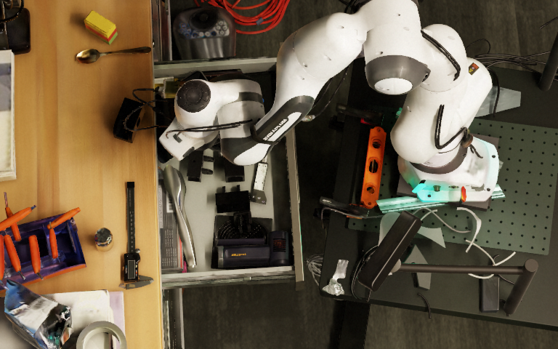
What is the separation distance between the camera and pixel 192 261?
3.449 metres

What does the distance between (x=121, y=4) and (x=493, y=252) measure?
3.324 feet

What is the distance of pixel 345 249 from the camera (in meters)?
3.458

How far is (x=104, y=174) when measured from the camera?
3.385 meters

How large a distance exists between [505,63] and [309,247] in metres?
0.799

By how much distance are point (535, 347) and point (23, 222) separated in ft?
5.145

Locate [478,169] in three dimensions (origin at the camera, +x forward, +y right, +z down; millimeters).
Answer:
(3385, 439, -12)

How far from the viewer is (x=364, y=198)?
345.4cm

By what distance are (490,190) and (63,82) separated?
38.83 inches

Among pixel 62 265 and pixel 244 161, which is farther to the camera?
pixel 62 265

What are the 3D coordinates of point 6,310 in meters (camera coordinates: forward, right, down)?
(3.124, -0.552, 0.276)

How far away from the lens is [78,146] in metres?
3.406

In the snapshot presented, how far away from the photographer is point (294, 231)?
3.422 meters

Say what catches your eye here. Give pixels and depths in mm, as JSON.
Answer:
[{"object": "orange spirit level", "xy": [374, 136], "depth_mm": 3505}, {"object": "small yellow block", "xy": [101, 25], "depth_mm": 3431}]

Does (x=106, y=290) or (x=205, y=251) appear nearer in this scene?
(x=106, y=290)

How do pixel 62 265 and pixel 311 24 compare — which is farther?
pixel 62 265

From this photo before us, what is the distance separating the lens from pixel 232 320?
424.0 cm

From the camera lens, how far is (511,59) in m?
3.589
